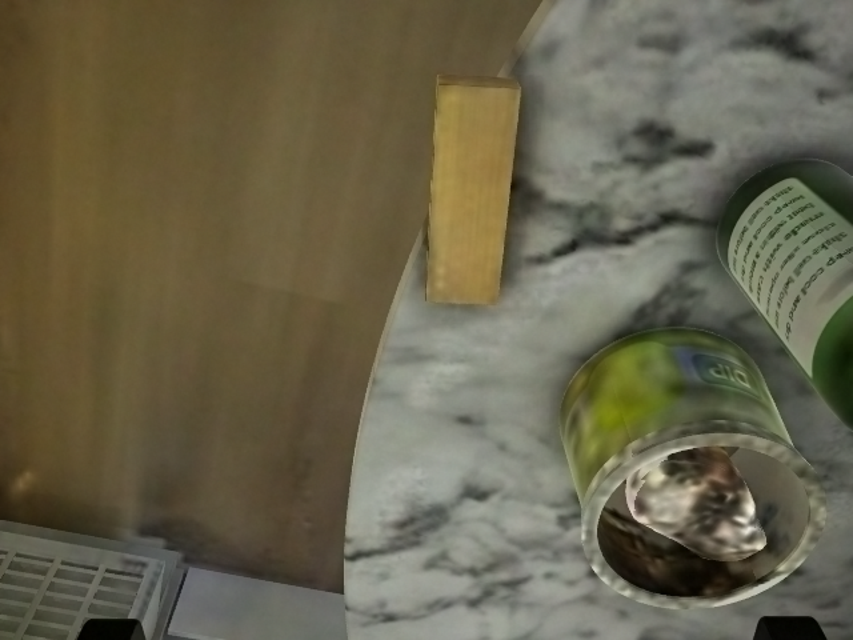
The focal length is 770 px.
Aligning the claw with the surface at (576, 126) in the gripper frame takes 5 cm right and 3 cm up.
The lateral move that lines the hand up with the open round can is 9 cm right.
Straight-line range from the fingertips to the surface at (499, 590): 26 cm.
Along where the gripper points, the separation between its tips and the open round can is 12 cm.
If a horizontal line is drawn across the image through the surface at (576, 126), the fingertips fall below it.
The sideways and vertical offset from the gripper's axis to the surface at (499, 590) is 3 cm right and 19 cm down.
